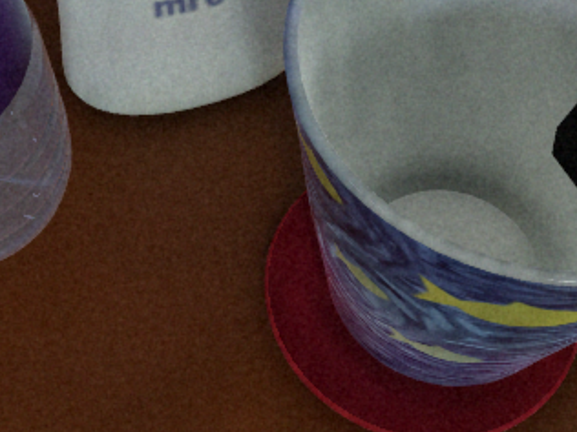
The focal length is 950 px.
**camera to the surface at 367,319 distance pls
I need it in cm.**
23cm

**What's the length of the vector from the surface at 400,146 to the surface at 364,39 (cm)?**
5cm

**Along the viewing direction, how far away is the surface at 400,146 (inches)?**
11in

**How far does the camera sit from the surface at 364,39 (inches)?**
9in

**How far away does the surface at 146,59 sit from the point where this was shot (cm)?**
28cm

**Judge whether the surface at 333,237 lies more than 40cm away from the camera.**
nope

